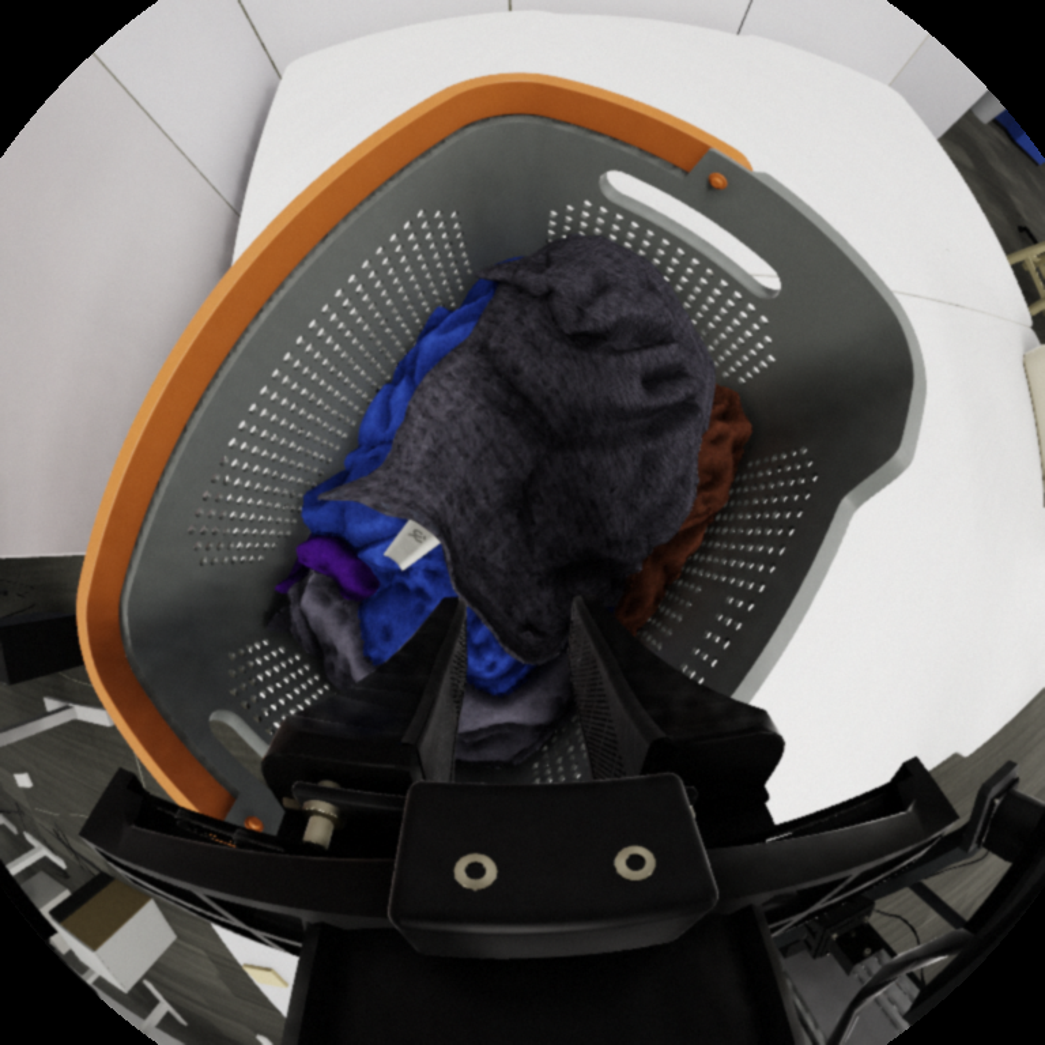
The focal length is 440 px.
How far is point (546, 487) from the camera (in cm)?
24.8
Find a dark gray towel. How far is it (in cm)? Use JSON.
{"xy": [553, 407], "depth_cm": 24.1}
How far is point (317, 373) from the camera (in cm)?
21.5
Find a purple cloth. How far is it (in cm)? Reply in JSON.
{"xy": [342, 565], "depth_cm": 27.4}
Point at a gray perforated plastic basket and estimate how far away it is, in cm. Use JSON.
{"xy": [838, 331], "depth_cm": 16.3}
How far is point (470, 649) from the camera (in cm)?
26.4
